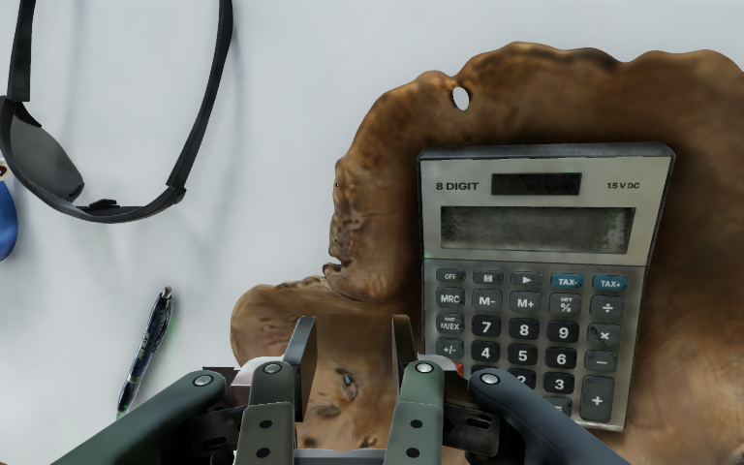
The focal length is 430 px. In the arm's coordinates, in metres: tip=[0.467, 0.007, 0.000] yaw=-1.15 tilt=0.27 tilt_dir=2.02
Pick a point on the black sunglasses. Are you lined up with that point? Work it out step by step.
Black sunglasses: at (26, 152)
Where the gripper would land: (386, 288)
Offset right in the picture ~ -0.252 m
Offset up in the picture ~ 0.067 m
Picture right, in the arm's axes = (cos(yaw), sin(yaw)) = (cos(-1.15), sin(-1.15)) = (0.408, -0.913)
Picture up, in the arm's axes = (-sin(yaw), cos(yaw)) = (0.913, 0.408)
Move = offset right * picture right + offset up * picture up = -0.252 * (0.408, -0.913) + 0.067 * (0.913, 0.408) = (-0.042, 0.257) m
New position = tip + move = (0.467, 0.007) + (-0.042, 0.257) = (0.425, 0.264) m
Distance to move = sqrt((-0.042)**2 + 0.257**2) = 0.260 m
Lined up (within 0.02 m)? 0.260 >= 0.02, so no
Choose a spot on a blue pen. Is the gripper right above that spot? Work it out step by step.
Blue pen: at (143, 360)
Where the gripper would land: (386, 288)
Offset right in the picture ~ -0.195 m
Offset up in the picture ~ -0.089 m
Picture right, in the arm's axes = (cos(yaw), sin(yaw)) = (cos(-1.15), sin(-1.15)) = (0.408, -0.913)
Picture up, in the arm's axes = (-sin(yaw), cos(yaw)) = (0.913, 0.408)
Move = offset right * picture right + offset up * picture up = -0.195 * (0.408, -0.913) + (-0.089) * (0.913, 0.408) = (-0.161, 0.142) m
New position = tip + move = (0.467, 0.007) + (-0.161, 0.142) = (0.306, 0.149) m
Distance to move = sqrt((-0.161)**2 + 0.142**2) = 0.215 m
Lined up (within 0.02 m)? 0.215 >= 0.02, so no
